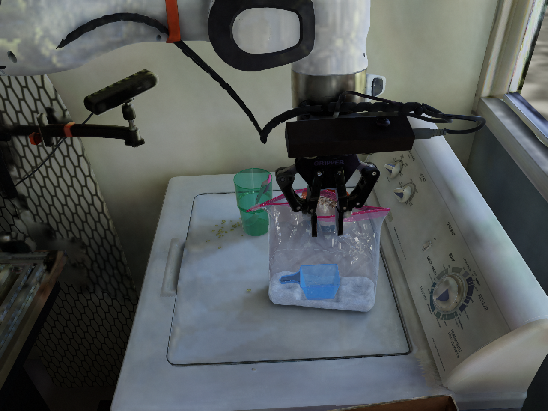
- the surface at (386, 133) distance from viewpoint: 48.1 cm
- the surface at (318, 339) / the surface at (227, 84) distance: 49.4 cm
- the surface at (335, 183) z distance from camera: 59.4 cm
